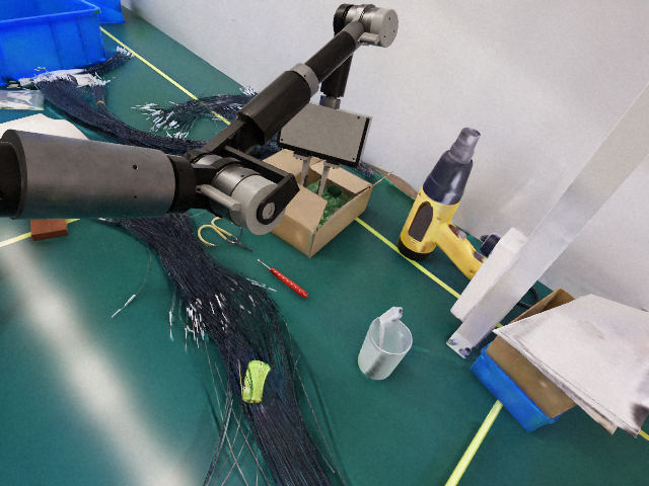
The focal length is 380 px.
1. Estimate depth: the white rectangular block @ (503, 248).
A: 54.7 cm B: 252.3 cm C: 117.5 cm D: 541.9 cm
A
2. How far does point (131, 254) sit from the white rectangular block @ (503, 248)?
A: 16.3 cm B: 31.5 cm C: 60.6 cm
C
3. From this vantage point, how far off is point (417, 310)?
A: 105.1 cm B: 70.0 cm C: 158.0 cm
B
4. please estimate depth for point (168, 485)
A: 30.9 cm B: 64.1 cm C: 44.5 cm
C
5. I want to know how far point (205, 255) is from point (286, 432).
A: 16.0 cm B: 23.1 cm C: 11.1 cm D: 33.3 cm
D
